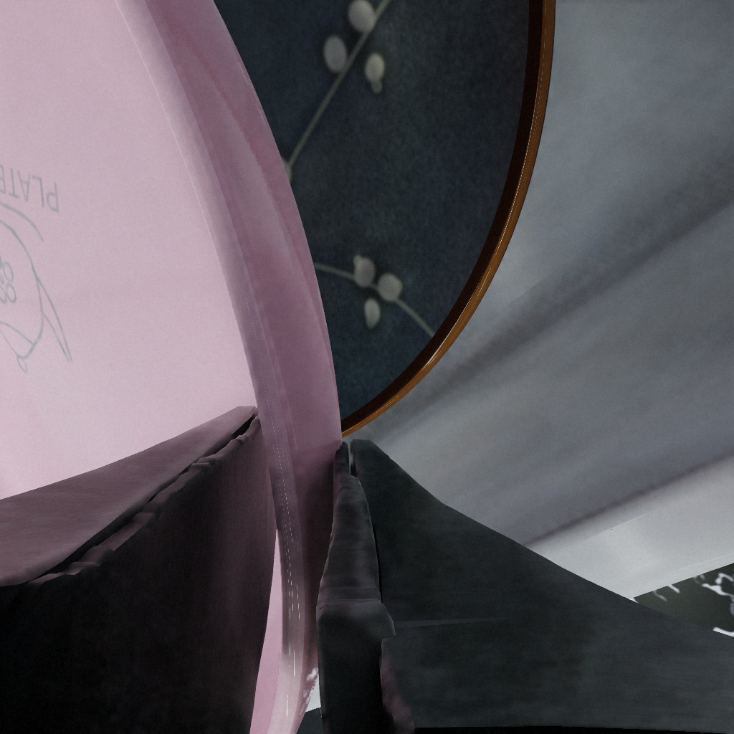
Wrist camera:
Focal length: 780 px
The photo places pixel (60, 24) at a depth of 4.7 inches.
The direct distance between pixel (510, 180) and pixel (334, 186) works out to 1.9 inches.
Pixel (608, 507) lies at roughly 5.2 inches from the camera.
